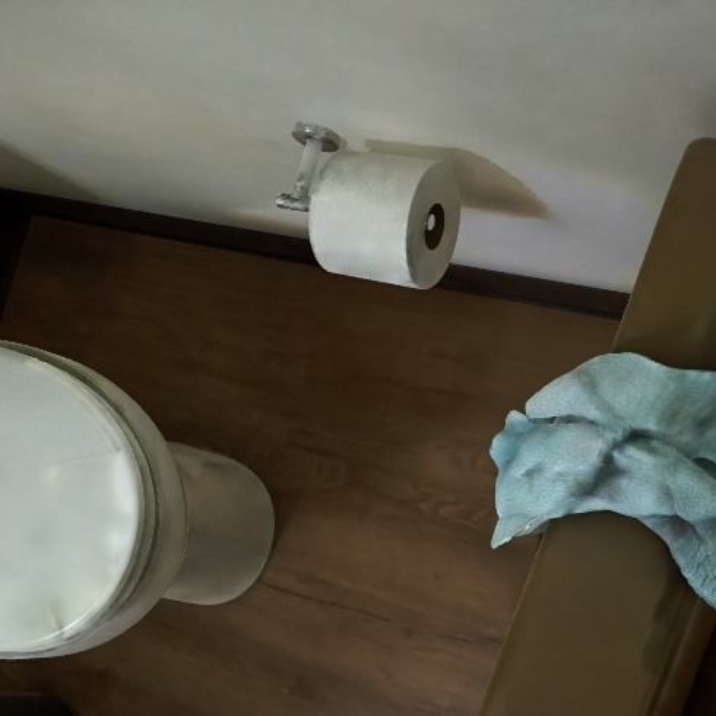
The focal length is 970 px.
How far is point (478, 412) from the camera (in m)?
1.406
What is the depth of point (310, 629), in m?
1.462
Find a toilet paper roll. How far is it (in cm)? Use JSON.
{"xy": [374, 222], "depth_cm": 88.7}
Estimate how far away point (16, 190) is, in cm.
166.4
